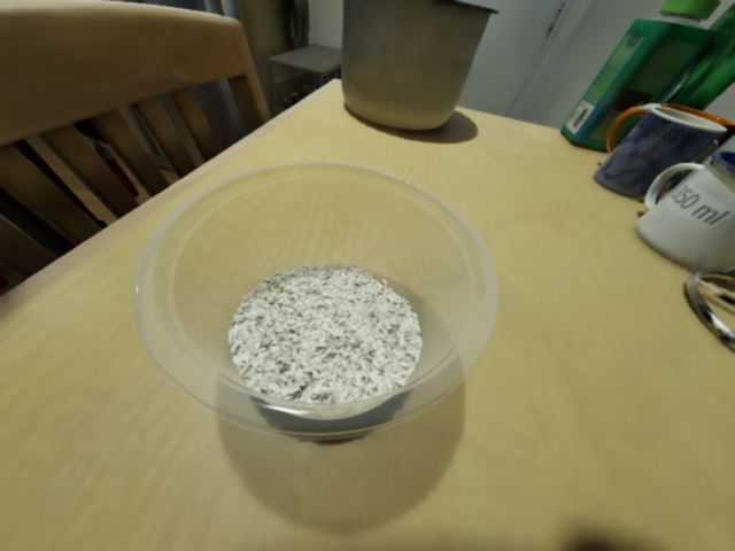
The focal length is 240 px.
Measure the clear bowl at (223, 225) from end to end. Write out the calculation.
Physical size ≈ 12.1 cm
Opposite edges: (133, 299), (498, 299)
Size in the image = 498 − 133 = 365 px
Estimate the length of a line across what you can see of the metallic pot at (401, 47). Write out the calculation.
Physical size ≈ 20.3 cm
Opposite edges: (341, 64), (472, 64)
Size in the image = 472 − 341 = 131 px
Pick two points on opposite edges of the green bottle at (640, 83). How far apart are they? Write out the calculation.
Physical size ≈ 11.1 cm
Opposite edges: (609, 56), (659, 100)
Size in the image = √((659 − 609)² + (100 − 56)²) = 67 px
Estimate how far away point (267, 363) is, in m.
0.116
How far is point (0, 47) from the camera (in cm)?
16.3
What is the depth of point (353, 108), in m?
0.412
